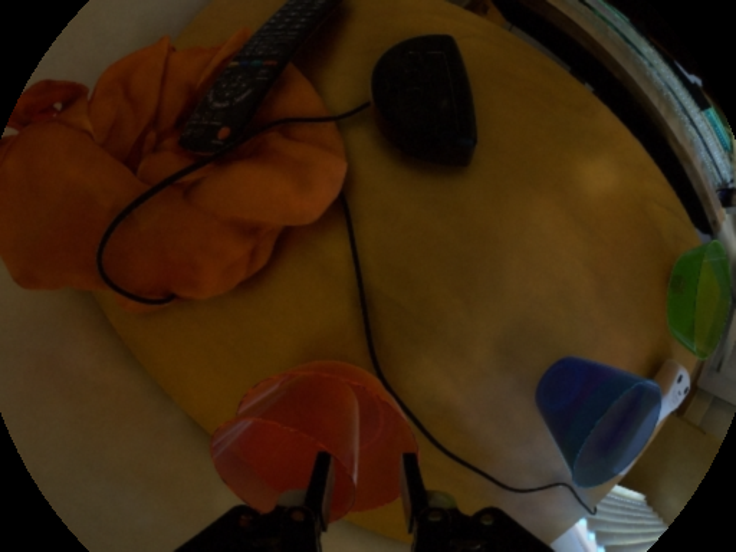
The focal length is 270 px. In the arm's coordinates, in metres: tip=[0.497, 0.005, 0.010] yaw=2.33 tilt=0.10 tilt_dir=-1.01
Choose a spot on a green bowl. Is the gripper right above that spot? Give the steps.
Green bowl: at (672, 314)
Where the gripper would land: (376, 401)
Offset right in the image ≈ 0.291 m
Offset up in the image ≈ 0.054 m
Image right, in the arm's axes = (cos(yaw), sin(yaw)) = (cos(2.33), sin(2.33)) = (-0.688, 0.725)
Image up, in the arm's axes = (-sin(yaw), cos(yaw)) = (-0.725, -0.688)
Move = offset right × image right + offset up × image up = 0.291 × (-0.688, 0.725) + 0.054 × (-0.725, -0.688) = (-0.239, 0.174) m
Goal = tip + move = (0.497, 0.005) + (-0.239, 0.174) = (0.258, 0.179) m
Length of the move = √((-0.239)² + 0.174²) = 0.296 m
Lined up (within 0.02 m)? 0.296 ≥ 0.02, so no
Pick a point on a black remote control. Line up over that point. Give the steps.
Black remote control: at (282, 36)
Where the gripper would land: (376, 401)
Offset right in the image ≈ -0.067 m
Offset up in the image ≈ 0.273 m
Image right, in the arm's axes = (cos(yaw), sin(yaw)) = (cos(2.33), sin(2.33)) = (-0.688, 0.725)
Image up, in the arm's axes = (-sin(yaw), cos(yaw)) = (-0.725, -0.688)
Move = offset right × image right + offset up × image up = -0.067 × (-0.688, 0.725) + 0.273 × (-0.725, -0.688) = (-0.152, -0.236) m
Goal = tip + move = (0.497, 0.005) + (-0.152, -0.236) = (0.345, -0.231) m
Length of the move = √((-0.152)² + (-0.236)²) = 0.281 m
Lined up to begin with (within 0.02 m)? 0.281 ≥ 0.02, so no
